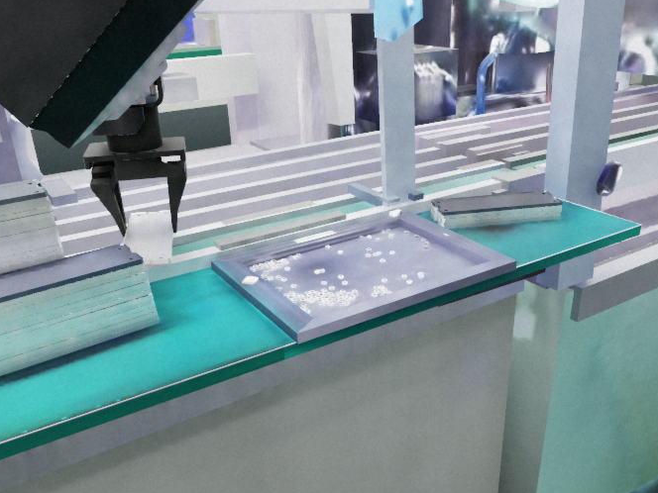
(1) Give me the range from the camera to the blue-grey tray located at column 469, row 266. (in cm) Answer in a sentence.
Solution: Seen from the camera, the blue-grey tray located at column 469, row 266 lies at a depth of 71.4 centimeters.
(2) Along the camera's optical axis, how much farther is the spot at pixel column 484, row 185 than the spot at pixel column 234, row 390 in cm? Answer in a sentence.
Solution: The range offset of the spot at pixel column 484, row 185 beyond the spot at pixel column 234, row 390 is 12.6 centimeters.
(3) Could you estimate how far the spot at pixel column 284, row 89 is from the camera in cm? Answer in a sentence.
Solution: The range from the camera to the spot at pixel column 284, row 89 is 188.8 centimeters.
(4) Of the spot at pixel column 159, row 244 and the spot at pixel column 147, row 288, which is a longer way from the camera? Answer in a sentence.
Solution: Of the spot at pixel column 159, row 244 and the spot at pixel column 147, row 288, the one with the larger depth is the spot at pixel column 159, row 244.
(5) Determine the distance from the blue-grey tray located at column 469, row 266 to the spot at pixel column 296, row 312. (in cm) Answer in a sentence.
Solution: The distance from the blue-grey tray located at column 469, row 266 to the spot at pixel column 296, row 312 is 21.7 centimeters.
